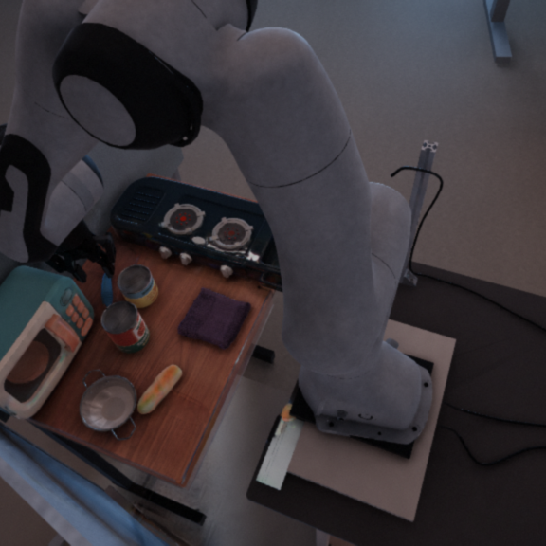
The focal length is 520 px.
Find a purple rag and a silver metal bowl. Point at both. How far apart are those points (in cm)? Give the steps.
Purple rag: pixel (222, 330), depth ≈ 97.3 cm
Silver metal bowl: pixel (107, 414), depth ≈ 91.1 cm
Offset in the image plane ≈ 23.8 cm
Depth offset = 97.3 - 91.1 = 6.2 cm
Straight-line distance = √(offset in the image plane² + depth offset²) = √(23.8² + 6.2²) = 24.6 cm
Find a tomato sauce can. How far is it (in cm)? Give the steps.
Position in the image: (121, 321)
Edges: (111, 304), (138, 350)
Apparent size = √((138 - 111)² + (350 - 304)²) = 53 px
Actual size ≈ 10.0 cm
Distance = focal length · actual size / apparent size = 520 · 10.0 / 53 = 98.1 cm
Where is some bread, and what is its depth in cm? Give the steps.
Position in the image: (156, 397)
Edges: (139, 413), (177, 365)
Apparent size = √((177 - 139)² + (413 - 365)²) = 61 px
Actual size ≈ 10.0 cm
Distance = focal length · actual size / apparent size = 520 · 10.0 / 61 = 85.2 cm
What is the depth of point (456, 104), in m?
2.361
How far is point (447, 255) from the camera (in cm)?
191.0
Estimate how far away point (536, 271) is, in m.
1.845
